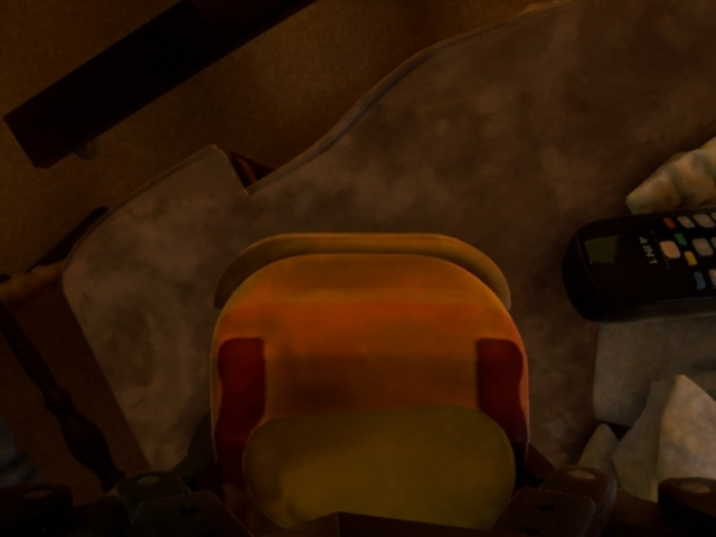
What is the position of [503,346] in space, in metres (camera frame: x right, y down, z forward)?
(0.031, 0.016, 0.127)

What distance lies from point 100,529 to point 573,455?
0.26 m

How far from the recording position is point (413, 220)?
0.29 m

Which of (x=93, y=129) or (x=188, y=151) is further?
(x=188, y=151)

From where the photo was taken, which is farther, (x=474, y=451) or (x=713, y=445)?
(x=713, y=445)

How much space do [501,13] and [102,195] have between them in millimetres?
617

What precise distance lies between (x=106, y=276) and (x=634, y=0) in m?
0.28

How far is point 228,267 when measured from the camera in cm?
15.0

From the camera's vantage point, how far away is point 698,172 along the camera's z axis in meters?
0.27

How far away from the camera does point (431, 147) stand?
0.932 feet

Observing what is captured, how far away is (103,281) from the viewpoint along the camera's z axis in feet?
0.96

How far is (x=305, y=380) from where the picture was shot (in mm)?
124

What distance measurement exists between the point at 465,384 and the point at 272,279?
0.05 m

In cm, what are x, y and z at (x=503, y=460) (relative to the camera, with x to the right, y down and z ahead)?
(2.9, 3.8, 11.9)

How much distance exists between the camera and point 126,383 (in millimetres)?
298

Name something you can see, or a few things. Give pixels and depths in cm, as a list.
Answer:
- black remote control (681,251): 23.9 cm
- rocking chair (82,446): 62.5 cm

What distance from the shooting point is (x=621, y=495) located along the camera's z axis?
0.12 meters

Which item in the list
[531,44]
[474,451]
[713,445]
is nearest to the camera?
[474,451]
